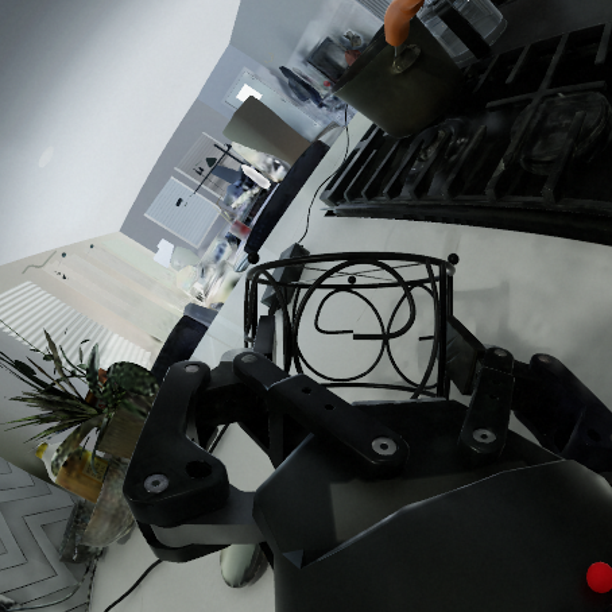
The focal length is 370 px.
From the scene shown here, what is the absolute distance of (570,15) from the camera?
0.858 ft

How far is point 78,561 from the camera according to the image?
65.1 centimetres

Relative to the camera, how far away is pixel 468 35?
14.14 inches

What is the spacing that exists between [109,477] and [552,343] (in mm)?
765

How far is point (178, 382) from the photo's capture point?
4.05 inches

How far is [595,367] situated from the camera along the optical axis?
153mm

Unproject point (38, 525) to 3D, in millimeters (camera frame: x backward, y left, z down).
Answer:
(-730, 786, 639)

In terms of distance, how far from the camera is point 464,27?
0.351 m

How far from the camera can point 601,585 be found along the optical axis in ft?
0.072

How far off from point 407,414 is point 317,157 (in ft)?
3.787

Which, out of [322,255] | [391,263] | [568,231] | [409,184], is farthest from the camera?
[409,184]

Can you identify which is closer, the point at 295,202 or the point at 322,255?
the point at 322,255

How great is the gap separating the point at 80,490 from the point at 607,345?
0.875 meters

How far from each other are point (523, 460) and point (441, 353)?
0.082m

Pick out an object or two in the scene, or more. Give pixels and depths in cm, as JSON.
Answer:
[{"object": "griddle plate", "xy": [549, 7], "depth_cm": 30.8}, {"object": "cast iron grate", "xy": [503, 173], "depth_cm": 25.7}, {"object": "potted plant", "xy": [126, 403], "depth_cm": 60.7}]

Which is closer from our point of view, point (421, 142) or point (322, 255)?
point (322, 255)

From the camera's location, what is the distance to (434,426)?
0.090 m

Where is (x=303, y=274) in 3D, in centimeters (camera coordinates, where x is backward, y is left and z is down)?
(-58.8, 0.3, -5.1)
